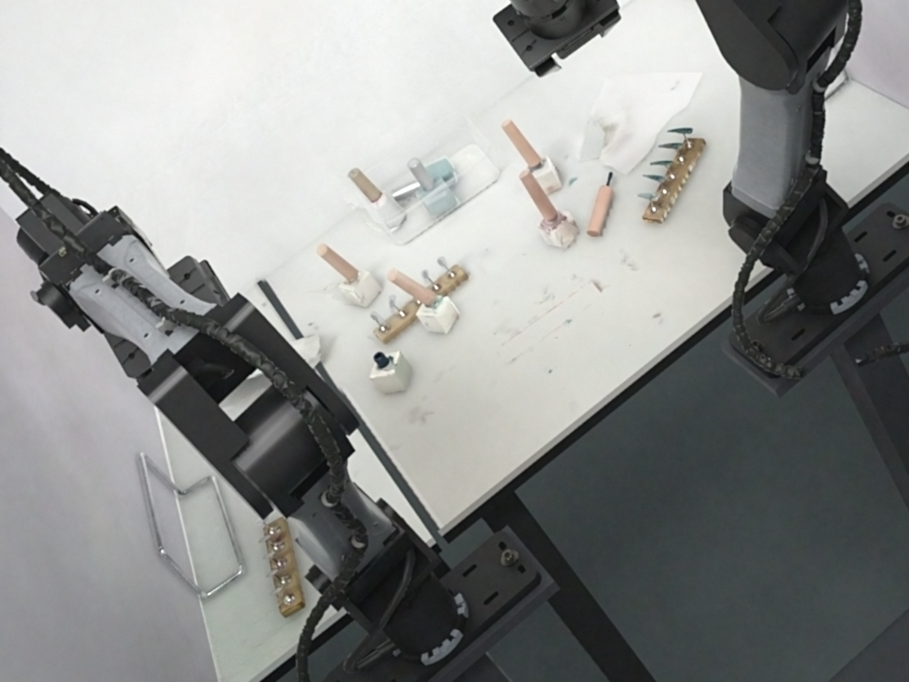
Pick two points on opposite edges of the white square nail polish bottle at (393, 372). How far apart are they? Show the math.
True span ~ 4.2 cm
Opposite edges: (370, 372), (410, 372)
Span in the image = 410 - 370 = 40 px
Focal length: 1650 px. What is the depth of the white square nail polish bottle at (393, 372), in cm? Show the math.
Depth = focal length * true span / span in the image = 1650 * 4.2 / 40 = 173.2 cm
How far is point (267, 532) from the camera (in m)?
1.578
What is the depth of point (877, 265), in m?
1.463
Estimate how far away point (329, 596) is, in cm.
128.1
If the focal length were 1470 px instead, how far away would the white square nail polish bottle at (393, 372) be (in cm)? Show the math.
Depth = focal length * true span / span in the image = 1470 * 4.2 / 40 = 154.3 cm
